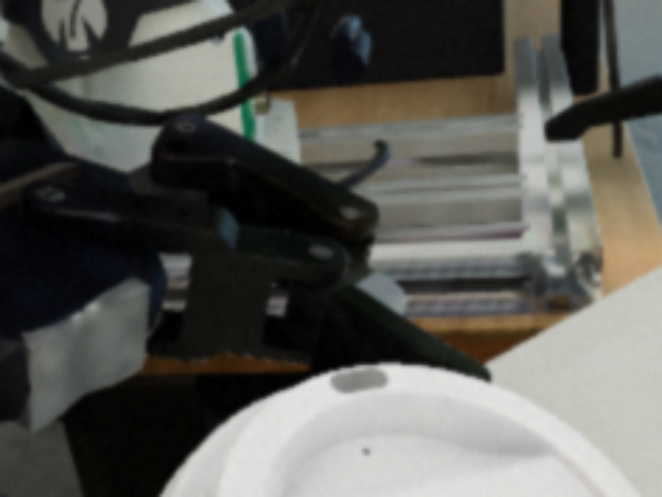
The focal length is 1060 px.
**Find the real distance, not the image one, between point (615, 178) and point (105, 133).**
0.340 m

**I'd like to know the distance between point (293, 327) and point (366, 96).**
0.756 m

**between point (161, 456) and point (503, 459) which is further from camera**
point (161, 456)

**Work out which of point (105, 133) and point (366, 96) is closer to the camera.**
point (105, 133)

